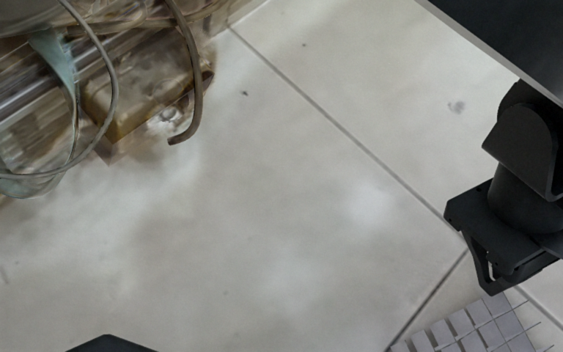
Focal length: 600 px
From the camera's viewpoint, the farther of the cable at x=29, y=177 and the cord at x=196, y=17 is the cord.
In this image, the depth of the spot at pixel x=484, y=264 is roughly 477 mm.
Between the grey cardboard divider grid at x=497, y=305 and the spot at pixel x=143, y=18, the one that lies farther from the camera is the grey cardboard divider grid at x=497, y=305.
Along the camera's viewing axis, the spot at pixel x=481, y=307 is 486 mm out.
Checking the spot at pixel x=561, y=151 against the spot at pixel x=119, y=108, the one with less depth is the spot at pixel x=561, y=151.
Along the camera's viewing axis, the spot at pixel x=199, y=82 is 454 mm out.
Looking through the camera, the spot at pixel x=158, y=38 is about 467 mm away.
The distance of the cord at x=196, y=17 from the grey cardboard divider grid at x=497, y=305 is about 339 mm.
